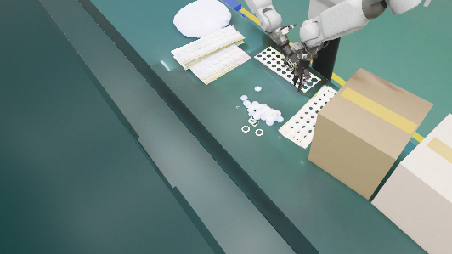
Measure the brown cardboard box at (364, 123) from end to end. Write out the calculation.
Real size ≈ 39.9 cm
Edges: (330, 174), (392, 84)
Size in the image = sqrt((392 - 330)^2 + (174 - 84)^2) = 109 px
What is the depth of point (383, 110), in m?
0.97
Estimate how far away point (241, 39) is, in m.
1.60
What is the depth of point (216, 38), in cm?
157.2
